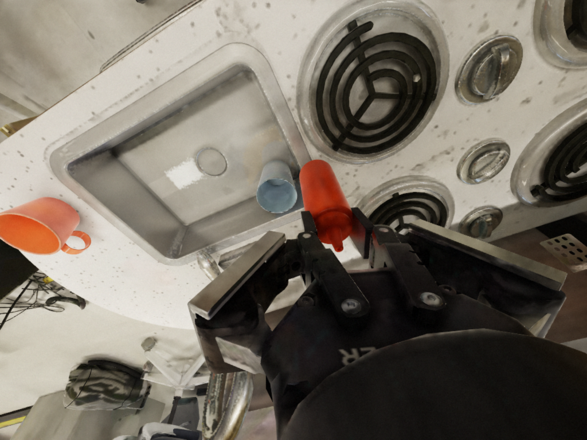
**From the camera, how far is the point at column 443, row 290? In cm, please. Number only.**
8.4

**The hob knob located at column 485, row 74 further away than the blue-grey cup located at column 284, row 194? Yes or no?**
No.

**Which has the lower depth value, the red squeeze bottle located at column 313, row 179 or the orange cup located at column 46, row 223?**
red squeeze bottle

